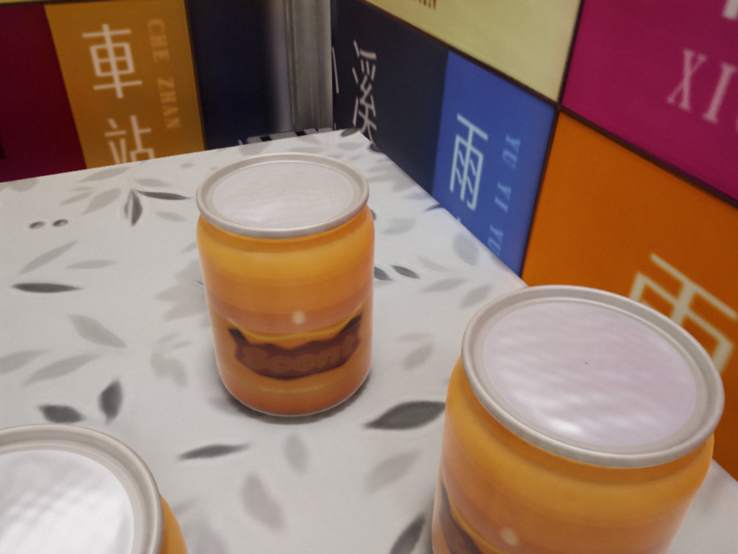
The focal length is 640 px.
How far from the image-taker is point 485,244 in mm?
367

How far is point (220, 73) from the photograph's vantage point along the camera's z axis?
537 mm

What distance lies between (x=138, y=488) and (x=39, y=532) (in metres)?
0.018

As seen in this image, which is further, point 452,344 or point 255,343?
point 452,344

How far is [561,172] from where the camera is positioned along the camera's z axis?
292 mm

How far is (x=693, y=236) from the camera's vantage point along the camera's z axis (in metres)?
0.231

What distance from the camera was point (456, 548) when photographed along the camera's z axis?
17.5 centimetres

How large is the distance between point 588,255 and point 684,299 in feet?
0.174

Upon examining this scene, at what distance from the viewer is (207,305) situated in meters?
0.241

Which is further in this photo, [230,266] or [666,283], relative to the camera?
[666,283]

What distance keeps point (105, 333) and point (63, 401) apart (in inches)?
1.70

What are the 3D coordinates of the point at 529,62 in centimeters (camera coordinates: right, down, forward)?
(7.5, -10.1, 30.0)

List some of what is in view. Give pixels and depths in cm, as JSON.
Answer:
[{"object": "orange cylindrical container", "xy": [267, 327], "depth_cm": 22.3}]

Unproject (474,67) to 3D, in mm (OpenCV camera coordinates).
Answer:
(57, -113, 343)

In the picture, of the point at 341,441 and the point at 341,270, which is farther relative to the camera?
the point at 341,441

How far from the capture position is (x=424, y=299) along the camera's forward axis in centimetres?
32.0

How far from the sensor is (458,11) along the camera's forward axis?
1.139ft

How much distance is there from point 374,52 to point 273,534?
1.145 ft
